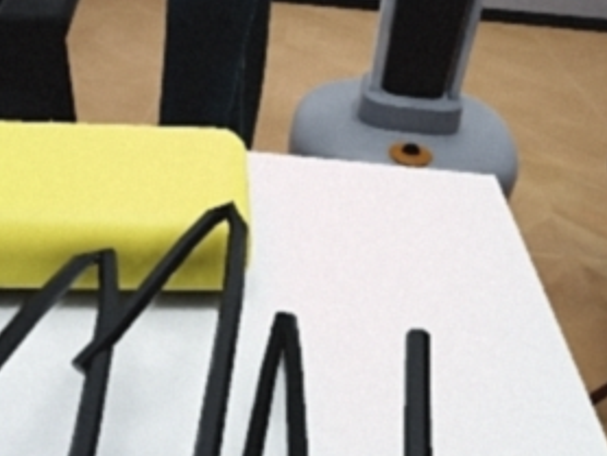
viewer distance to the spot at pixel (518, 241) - 24cm
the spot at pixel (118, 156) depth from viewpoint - 21cm
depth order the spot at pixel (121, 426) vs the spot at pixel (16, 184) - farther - The spot at pixel (16, 184)
